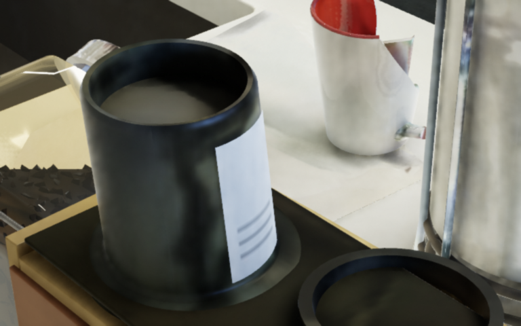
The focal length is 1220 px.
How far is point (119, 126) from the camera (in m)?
0.419
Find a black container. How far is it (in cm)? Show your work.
Position in the image: (157, 166)
Edges: (139, 42), (211, 308)
Span in pixels = sqrt((211 - 139)^2 + (308 - 42)^2) = 276 px
True span ≈ 10.5 cm
Distance = focal length * true span / span in pixels = 1220 * 10.5 / 276 = 46.4 cm
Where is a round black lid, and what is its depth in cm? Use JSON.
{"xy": [429, 268], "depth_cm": 46.8}
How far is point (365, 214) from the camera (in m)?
0.845
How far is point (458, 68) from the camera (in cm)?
68.6
